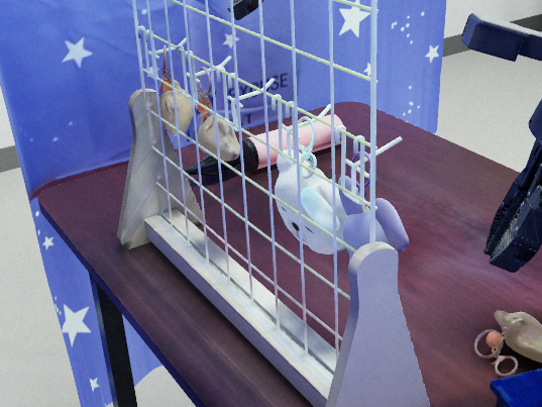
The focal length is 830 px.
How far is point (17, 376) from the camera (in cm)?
203.0
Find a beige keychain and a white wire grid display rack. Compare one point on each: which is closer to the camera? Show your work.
Beige keychain: at (526, 336), depth ≈ 78.6 cm
White wire grid display rack: at (375, 385), depth ≈ 68.8 cm
Depths: 68.8 < 78.6
Answer: white wire grid display rack
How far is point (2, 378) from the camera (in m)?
2.027
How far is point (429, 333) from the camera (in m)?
0.852
